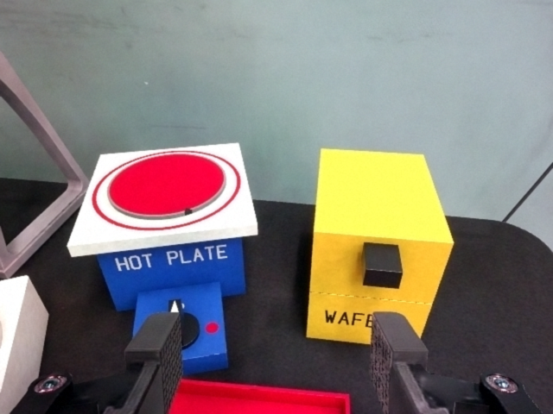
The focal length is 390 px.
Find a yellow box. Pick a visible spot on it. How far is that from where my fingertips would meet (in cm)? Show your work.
Where the fingertips would meet: pixel (275, 350), depth ≈ 10.0 cm
Yellow box: pixel (364, 263), depth ≈ 26.9 cm
Ahead = object depth − fingertip depth = 26.9 − 10.0 = 16.9 cm
Right of the fingertips ≈ 6.0 cm
Down from the fingertips ≈ 0.2 cm
Straight-line distance = √(ahead² + right² + down²) = √(16.9² + 6.0² + 0.2²) = 17.9 cm
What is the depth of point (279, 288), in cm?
40.1
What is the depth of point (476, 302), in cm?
38.5
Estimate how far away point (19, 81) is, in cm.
39.9
